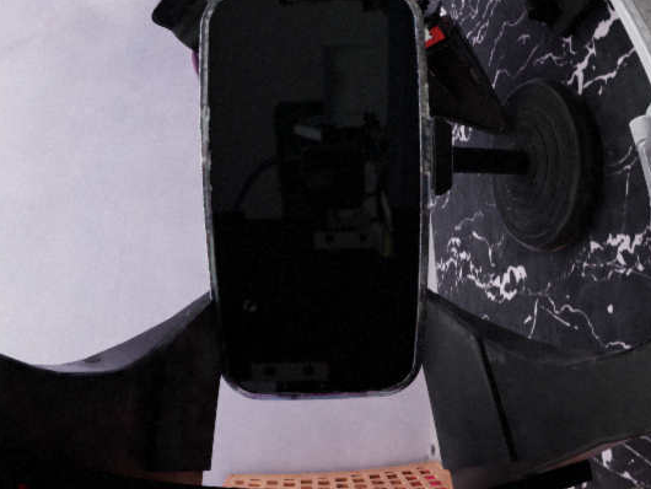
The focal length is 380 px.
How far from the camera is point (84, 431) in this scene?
1.98 inches

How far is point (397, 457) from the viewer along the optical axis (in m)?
0.434

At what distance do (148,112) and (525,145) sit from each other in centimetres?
51.7

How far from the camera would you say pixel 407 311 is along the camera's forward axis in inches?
5.18

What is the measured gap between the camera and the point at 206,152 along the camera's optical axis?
0.119 metres

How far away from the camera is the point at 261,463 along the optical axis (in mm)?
422

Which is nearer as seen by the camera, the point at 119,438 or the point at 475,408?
the point at 119,438

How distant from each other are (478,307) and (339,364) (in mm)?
247

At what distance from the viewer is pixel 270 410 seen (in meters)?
0.438

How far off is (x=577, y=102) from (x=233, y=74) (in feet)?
0.593

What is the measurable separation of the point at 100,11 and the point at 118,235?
49.2cm

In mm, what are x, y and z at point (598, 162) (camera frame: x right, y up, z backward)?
(146, 45, -166)

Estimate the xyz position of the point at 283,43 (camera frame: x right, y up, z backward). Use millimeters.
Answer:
(-14, 67, -114)

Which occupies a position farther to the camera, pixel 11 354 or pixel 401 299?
pixel 11 354

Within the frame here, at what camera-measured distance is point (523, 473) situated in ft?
0.215

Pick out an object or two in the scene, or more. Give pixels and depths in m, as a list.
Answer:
- phone [343, 329]: 0.132 m
- black round base stand [539, 136]: 0.199 m

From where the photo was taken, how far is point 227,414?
433 mm
